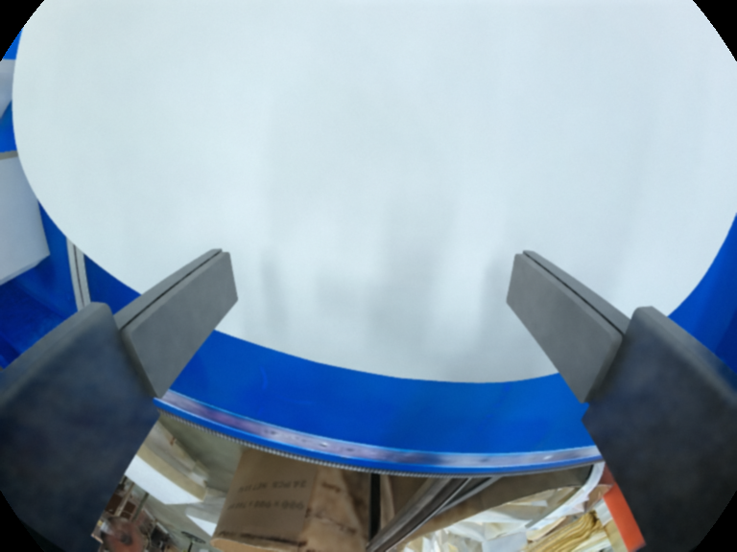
please estimate depth for the flat metal strip at pixel (399, 459)
A) 33.9 centimeters
B) 75.8 centimeters
C) 113.2 centimeters
D) 50.7 centimeters
-> A
what depth is the point at (193, 262) at
A) 7.5 centimeters
B) 15.9 centimeters
-> A
Which one is more in the foreground, the point at (338, 340) or the point at (257, 372)?
A) the point at (257, 372)
B) the point at (338, 340)
-> B
Less than 9 centimeters between the lens and the point at (466, 283)?
A) Yes
B) No
-> B
Please determine how far apart the point at (193, 262) and the flat metal strip at pixel (399, 459) are.
A) 23.7 centimeters
B) 94.2 centimeters
C) 37.6 centimeters
D) 59.5 centimeters
-> C
How far is the point at (571, 449) beyond the point at (631, 271) as seen from the camera?
A) 16.3 centimeters
B) 11.3 centimeters
C) 7.8 centimeters
D) 23.6 centimeters
-> D
Estimate the distance that separates the point at (338, 340) and the point at (74, 240).
A) 17.7 centimeters
B) 26.1 centimeters
-> A
Need depth of the point at (74, 240) from the camera.
A) 3.1 centimeters
B) 11.6 centimeters
C) 6.0 centimeters
-> B
